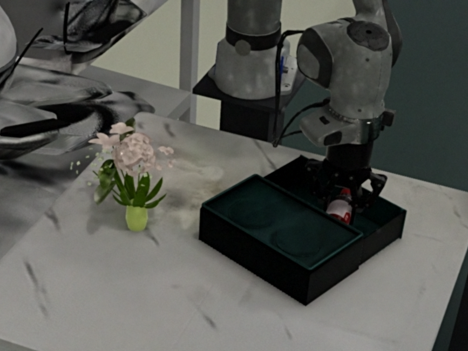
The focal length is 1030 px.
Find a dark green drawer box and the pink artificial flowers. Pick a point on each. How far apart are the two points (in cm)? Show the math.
Dark green drawer box: at (283, 244), depth ≈ 166.9 cm
Pink artificial flowers: at (132, 153), depth ≈ 168.3 cm
Gap across the image ≈ 28.8 cm
Depth gap = 168.3 − 166.9 = 1.4 cm
Total distance = √(gap across the image² + depth gap²) = √(28.8² + 1.4²) = 28.8 cm
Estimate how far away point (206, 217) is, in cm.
173.8
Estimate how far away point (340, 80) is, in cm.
160.2
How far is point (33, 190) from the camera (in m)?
2.643
